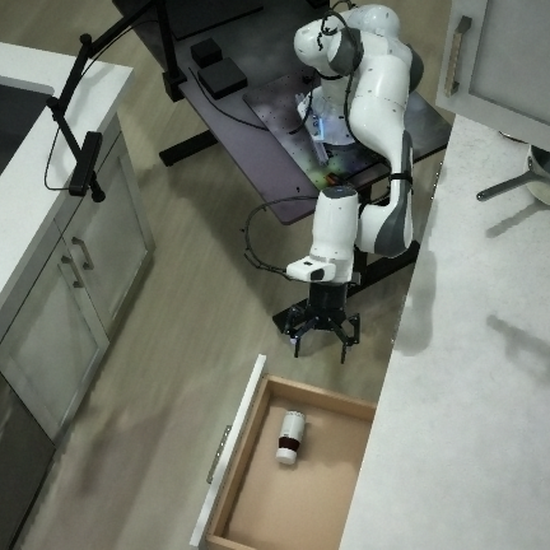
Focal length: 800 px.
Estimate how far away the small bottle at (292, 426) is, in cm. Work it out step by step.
Real size ~ 8.9 cm
Edge pixels: (287, 448), (297, 411)
Size in pixels = sqrt((297 - 287)**2 + (448 - 411)**2) = 38 px
Depth = focal length * real size / size in pixels = 800 * 8.9 / 38 = 187.4 cm
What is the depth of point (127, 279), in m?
2.84
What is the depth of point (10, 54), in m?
2.36
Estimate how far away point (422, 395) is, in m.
1.69
